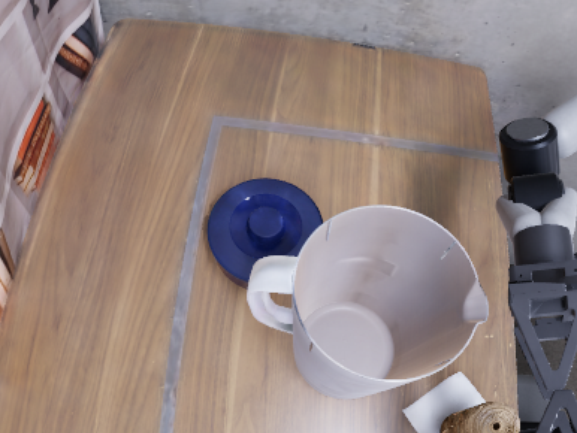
the white pitcher @ (392, 272) distance to camera ... 552 millimeters
the spot at (494, 414) distance to camera ... 500 millimeters
the spot at (178, 365) distance from viewpoint ... 623 millimeters
farther target (the spot at (464, 162), the spot at (558, 109)) ... The spot at (464, 162)
